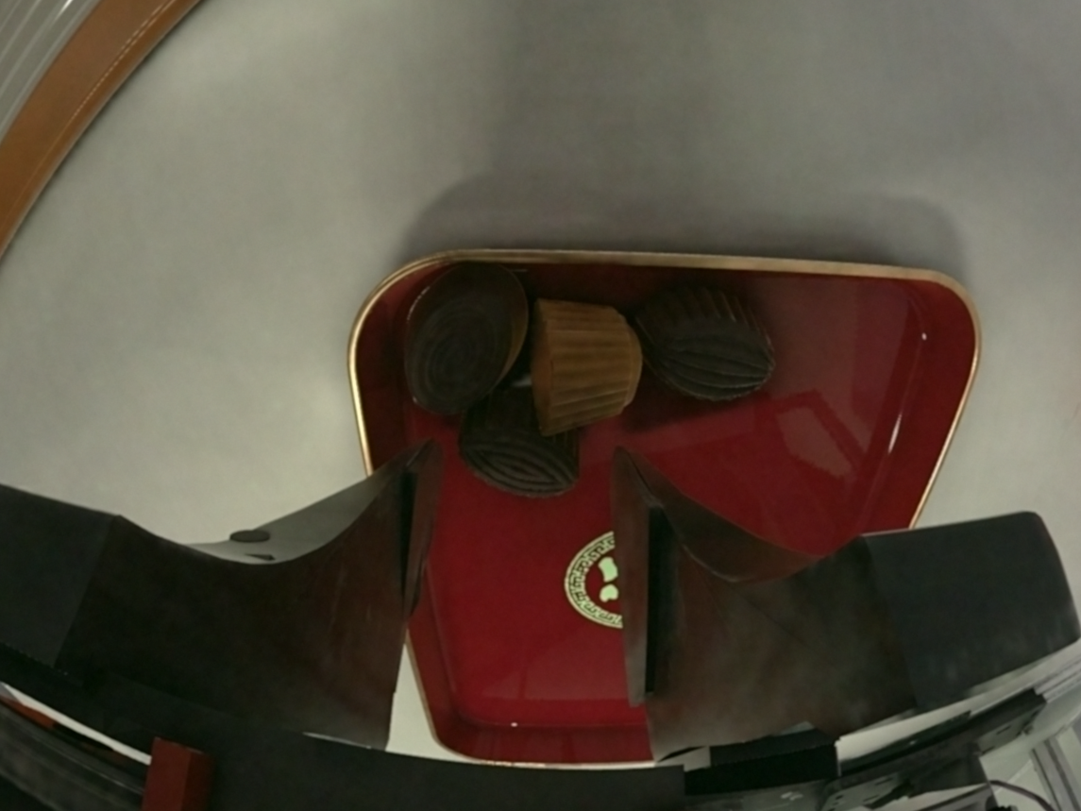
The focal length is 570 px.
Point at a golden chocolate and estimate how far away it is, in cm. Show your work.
Pixel: (591, 384)
Edge pixels: (583, 424), (587, 304)
Size in pixels = sqrt((587 - 583)**2 + (424 - 304)**2) = 120 px
True size ~ 2.8 cm
Depth = focal length * true size / size in pixels = 570 * 2.8 / 120 = 13.3 cm
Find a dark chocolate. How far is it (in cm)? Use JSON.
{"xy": [714, 355], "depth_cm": 12.7}
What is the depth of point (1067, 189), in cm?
12.1
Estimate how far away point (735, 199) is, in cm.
13.2
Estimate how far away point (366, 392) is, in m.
0.134
